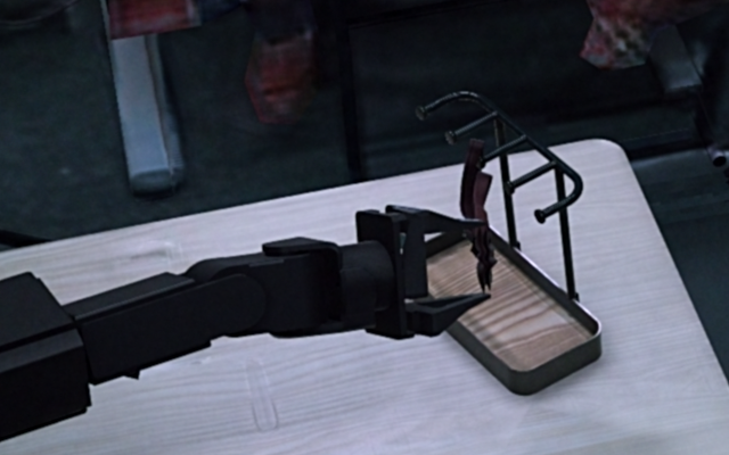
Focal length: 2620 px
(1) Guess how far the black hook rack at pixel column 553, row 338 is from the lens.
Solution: 2.34m.
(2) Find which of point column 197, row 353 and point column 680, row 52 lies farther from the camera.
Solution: Point column 680, row 52.
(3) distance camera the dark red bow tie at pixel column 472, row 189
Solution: 2.28m.
